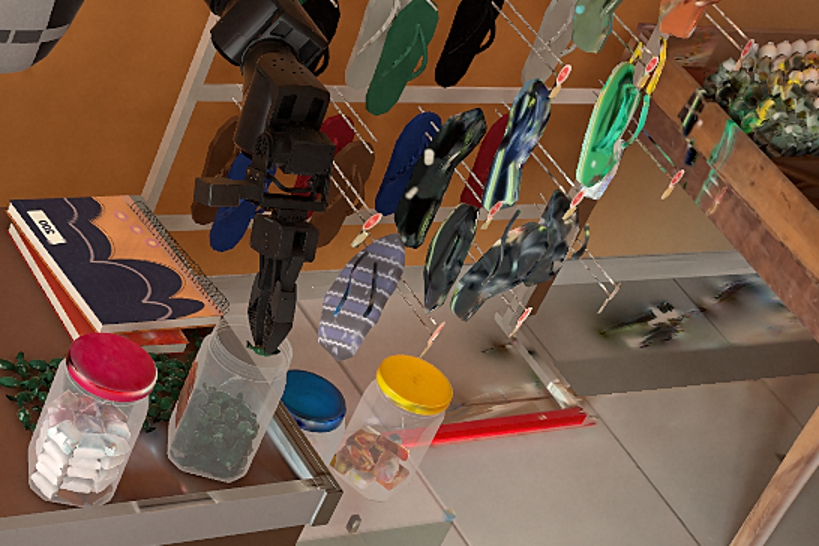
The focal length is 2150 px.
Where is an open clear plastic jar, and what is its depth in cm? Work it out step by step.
Location: (239, 398)
Endpoints: (186, 380), (271, 418)
Size in the image = sqrt((271 - 186)^2 + (418 - 380)^2) = 93 px
Physical size: about 12.8 cm
Depth = focal length * physical size / size in the image = 2150 * 12.8 / 93 = 295.9 cm
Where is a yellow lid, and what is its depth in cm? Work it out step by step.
Location: (404, 384)
Endpoints: (379, 367), (449, 402)
Size in the image = sqrt((449 - 379)^2 + (402 - 367)^2) = 78 px
Physical size: about 11.9 cm
Depth = focal length * physical size / size in the image = 2150 * 11.9 / 78 = 328.0 cm
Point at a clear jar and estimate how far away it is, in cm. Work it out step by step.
Location: (72, 458)
Endpoints: (37, 422), (128, 459)
Size in the image = sqrt((128 - 37)^2 + (459 - 422)^2) = 98 px
Physical size: about 12.9 cm
Depth = focal length * physical size / size in the image = 2150 * 12.9 / 98 = 283.0 cm
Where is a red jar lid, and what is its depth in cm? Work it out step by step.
Location: (92, 354)
Endpoints: (70, 346), (152, 388)
Size in the image = sqrt((152 - 70)^2 + (388 - 346)^2) = 92 px
Physical size: about 11.3 cm
Depth = focal length * physical size / size in the image = 2150 * 11.3 / 92 = 264.1 cm
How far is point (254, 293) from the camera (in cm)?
276.8
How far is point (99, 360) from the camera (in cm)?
263.2
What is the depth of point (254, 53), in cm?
289.6
